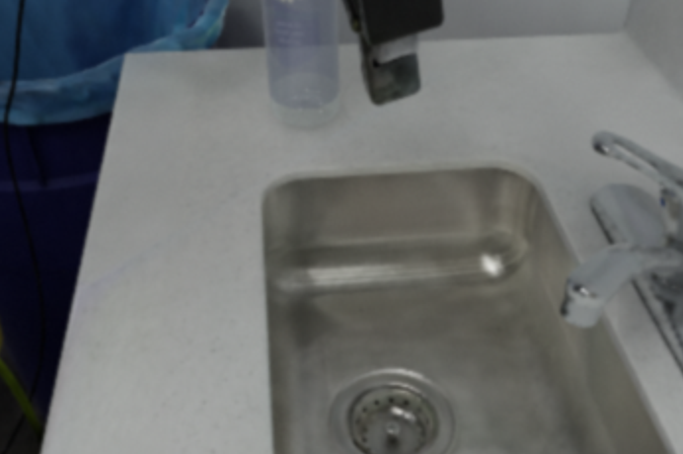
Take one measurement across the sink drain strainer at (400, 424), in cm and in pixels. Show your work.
Physical size ≈ 8.2 cm
Edge pixels: (349, 424), (435, 424)
Size in the image = 435 - 349 = 86 px
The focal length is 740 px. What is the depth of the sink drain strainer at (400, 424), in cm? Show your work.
Distance = focal length × physical size / size in the image = 740 × 8.2 / 86 = 70.6 cm
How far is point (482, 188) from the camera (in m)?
0.771
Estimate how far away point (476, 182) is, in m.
0.765
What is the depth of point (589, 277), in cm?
40.0
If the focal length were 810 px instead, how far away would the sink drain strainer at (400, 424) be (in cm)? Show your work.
Distance = focal length × physical size / size in the image = 810 × 8.2 / 86 = 77.2 cm
